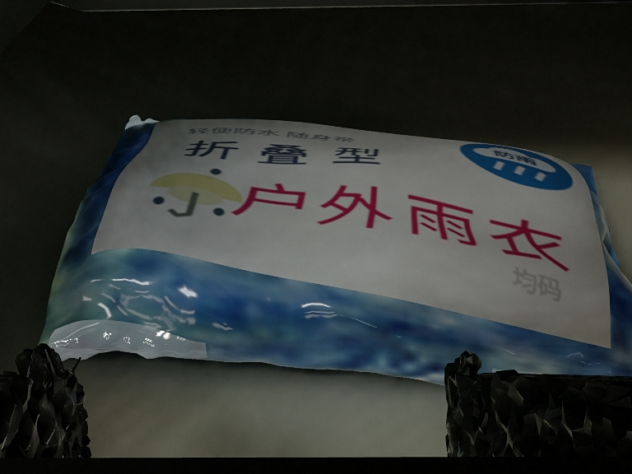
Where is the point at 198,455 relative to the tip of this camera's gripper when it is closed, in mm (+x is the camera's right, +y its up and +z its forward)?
(-14, -15, 48)

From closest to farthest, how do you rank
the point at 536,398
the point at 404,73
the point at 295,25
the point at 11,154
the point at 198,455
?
the point at 536,398 → the point at 198,455 → the point at 11,154 → the point at 404,73 → the point at 295,25

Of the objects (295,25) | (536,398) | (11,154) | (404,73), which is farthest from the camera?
(295,25)

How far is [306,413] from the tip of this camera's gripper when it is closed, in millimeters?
58

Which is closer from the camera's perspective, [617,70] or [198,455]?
[198,455]

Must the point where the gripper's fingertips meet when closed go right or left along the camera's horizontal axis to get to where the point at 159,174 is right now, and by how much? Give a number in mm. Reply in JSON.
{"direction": "left", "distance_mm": 26}

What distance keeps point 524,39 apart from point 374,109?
0.082m

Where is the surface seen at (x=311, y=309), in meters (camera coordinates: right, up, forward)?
(-0.001, -0.013, 0.176)

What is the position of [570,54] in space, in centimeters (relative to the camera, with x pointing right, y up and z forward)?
(8.7, 6.2, 32.7)

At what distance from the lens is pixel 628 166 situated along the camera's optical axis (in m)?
0.261

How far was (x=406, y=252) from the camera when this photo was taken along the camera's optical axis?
0.601 feet

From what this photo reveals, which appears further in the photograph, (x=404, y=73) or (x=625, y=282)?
(x=404, y=73)

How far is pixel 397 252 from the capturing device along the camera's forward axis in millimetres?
183

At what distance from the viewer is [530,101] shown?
0.295 meters

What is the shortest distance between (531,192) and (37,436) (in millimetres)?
137

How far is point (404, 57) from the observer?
32.2 centimetres

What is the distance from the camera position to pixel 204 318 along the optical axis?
0.575 feet

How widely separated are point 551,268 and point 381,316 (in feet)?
0.123

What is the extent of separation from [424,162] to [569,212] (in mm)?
33

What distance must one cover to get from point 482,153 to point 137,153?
8.0 centimetres

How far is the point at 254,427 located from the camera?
17.3cm

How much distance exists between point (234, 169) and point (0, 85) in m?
0.127

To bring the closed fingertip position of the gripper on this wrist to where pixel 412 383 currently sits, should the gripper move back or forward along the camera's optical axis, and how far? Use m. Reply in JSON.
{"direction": "forward", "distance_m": 0.065}

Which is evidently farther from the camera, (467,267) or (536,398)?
(467,267)

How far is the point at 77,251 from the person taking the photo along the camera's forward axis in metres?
0.187

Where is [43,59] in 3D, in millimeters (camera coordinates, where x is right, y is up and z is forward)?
(-91, 59, 313)

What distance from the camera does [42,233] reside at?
0.225 m
